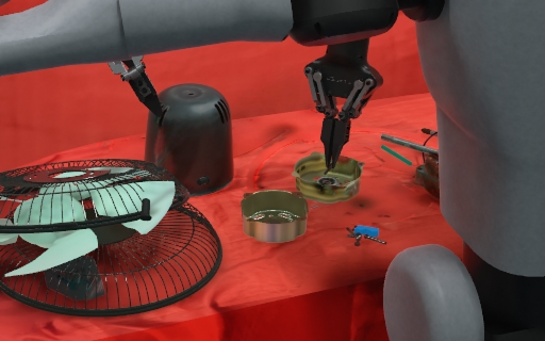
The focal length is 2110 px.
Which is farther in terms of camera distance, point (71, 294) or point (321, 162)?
point (321, 162)

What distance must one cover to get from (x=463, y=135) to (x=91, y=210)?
2.002ft

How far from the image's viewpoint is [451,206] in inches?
79.23

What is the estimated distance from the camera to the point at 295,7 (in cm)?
181.1

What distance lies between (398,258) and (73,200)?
45.5 centimetres

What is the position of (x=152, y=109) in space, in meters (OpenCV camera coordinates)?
(-0.127, -0.065, 2.234)

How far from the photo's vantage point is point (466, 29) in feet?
5.994

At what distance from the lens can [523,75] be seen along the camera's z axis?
182.6cm

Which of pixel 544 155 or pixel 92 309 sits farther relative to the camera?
pixel 92 309

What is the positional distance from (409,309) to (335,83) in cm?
52.1

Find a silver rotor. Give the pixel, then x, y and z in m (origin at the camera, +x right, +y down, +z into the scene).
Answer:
(383, 136), at (0.134, -0.040, 2.541)

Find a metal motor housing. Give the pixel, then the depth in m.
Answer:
(279, 205), 2.489 m

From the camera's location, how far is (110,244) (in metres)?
2.342

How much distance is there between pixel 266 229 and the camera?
95.15 inches

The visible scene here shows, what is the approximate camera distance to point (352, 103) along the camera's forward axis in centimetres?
250.5

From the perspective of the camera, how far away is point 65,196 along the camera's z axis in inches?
92.40

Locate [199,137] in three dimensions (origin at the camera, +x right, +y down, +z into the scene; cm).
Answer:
(-8.6, -3.8, 249.3)

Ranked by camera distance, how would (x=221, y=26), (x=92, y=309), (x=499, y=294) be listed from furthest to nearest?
1. (x=92, y=309)
2. (x=499, y=294)
3. (x=221, y=26)

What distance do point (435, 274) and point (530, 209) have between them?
0.136 m

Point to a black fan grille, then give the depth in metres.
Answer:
(124, 232), 2.365 metres

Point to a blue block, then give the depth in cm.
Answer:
[360, 229], 244.2 cm
